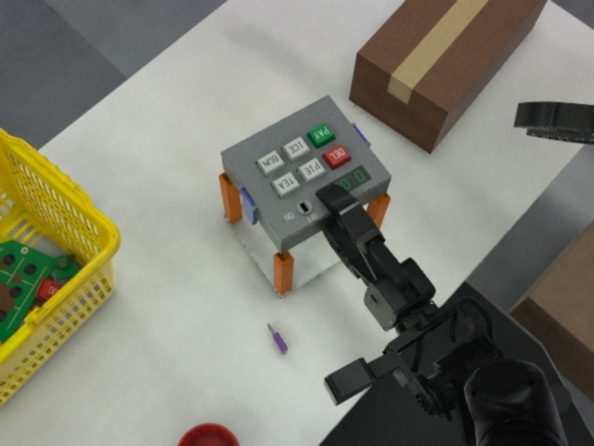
Input: Does the yellow basket @ (x=105, y=271) lie beyond 50 cm of the camera?
Options: No | Yes
Output: Yes
Input: What's the camera's distance to the carton @ (x=435, y=60)?
Options: 203 cm | 97 cm | 46 cm | 22 cm
Output: 97 cm
Input: Find out if the red key @ (x=331, y=155) is farther than 110 cm from the camera
Options: Yes | No
Output: No
Input: If you measured from the camera, would the bun key @ (x=272, y=166) or the spot at pixel (x=214, y=165) be closer?
Options: the bun key @ (x=272, y=166) | the spot at pixel (x=214, y=165)
Output: the bun key @ (x=272, y=166)
Input: How far are the green key @ (x=321, y=133) and the carton @ (x=435, y=60) from each other?
Options: 14 cm | 25 cm | 5 cm | 8 cm
Output: 25 cm
